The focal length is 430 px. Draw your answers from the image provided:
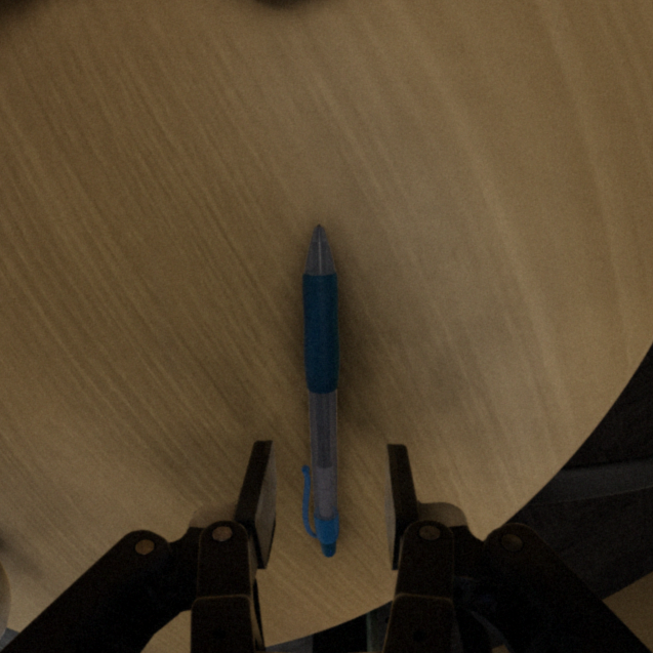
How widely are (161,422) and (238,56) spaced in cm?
13.1

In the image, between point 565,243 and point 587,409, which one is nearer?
point 565,243

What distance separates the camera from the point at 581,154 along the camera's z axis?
115mm

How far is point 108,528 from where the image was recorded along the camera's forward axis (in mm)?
181

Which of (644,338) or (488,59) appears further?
(644,338)

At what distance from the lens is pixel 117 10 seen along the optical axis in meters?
0.103

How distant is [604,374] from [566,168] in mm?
80

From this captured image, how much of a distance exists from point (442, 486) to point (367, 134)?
0.134m

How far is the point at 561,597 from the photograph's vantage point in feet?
0.218

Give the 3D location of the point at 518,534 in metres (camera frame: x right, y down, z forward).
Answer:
(0.044, 0.047, 0.084)

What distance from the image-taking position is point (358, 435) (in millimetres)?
154

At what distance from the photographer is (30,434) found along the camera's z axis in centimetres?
16.2

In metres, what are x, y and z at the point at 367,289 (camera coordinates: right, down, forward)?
(0.013, -0.012, 0.135)

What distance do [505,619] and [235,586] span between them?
0.218 feet

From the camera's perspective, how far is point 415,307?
0.447ft

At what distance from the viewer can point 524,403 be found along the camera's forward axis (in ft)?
0.484

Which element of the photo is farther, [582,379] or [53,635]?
[582,379]
